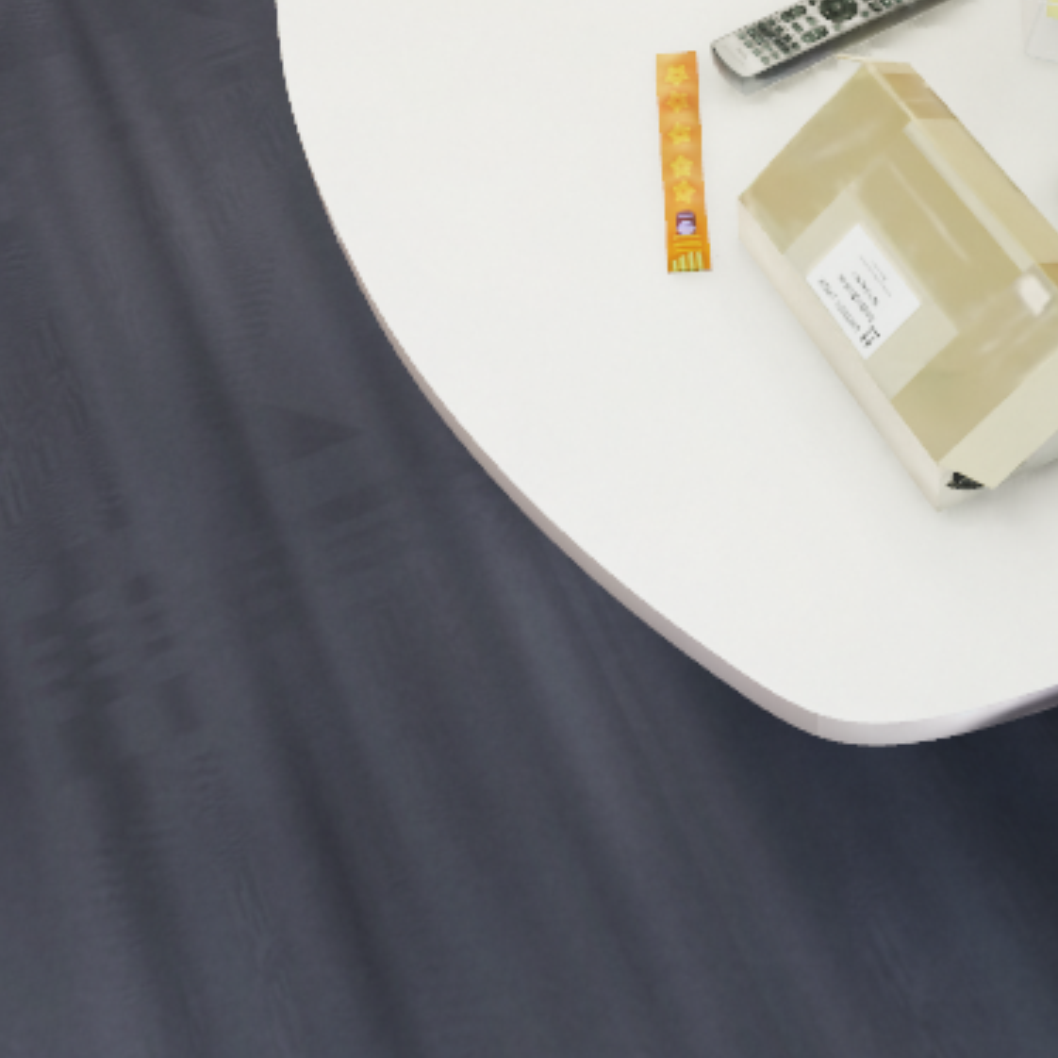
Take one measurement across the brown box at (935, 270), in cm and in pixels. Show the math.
Physical span ≈ 16.4 cm
Edges: (821, 353), (1032, 201)
Span in the image = √((1032 - 821)² + (353 - 201)²) = 260 px
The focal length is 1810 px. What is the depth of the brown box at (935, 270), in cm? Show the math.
Distance from the camera = focal length × physical span / span in the image = 1810 × 16.4 / 260 = 114.2 cm
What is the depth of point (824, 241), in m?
1.157
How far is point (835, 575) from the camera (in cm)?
108.5
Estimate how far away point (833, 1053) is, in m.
1.658
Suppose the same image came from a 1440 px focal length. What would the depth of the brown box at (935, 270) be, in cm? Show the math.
Distance from the camera = focal length × physical span / span in the image = 1440 × 16.4 / 260 = 90.8 cm
